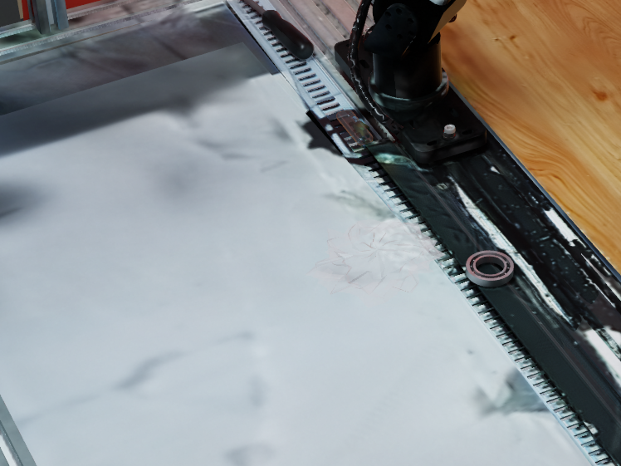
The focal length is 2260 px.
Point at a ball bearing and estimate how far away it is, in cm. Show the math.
Location: (471, 263)
Endpoints: (465, 268), (513, 268)
Span in pixels = 513 − 465 = 48 px
True span ≈ 4.1 cm
Distance from the camera = focal length × true span ÷ span in pixels = 2260 × 4.1 ÷ 48 = 193.0 cm
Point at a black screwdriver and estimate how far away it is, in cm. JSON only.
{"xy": [291, 34], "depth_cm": 221.5}
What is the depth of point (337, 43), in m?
2.200
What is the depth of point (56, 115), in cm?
214.8
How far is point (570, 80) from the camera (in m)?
2.171
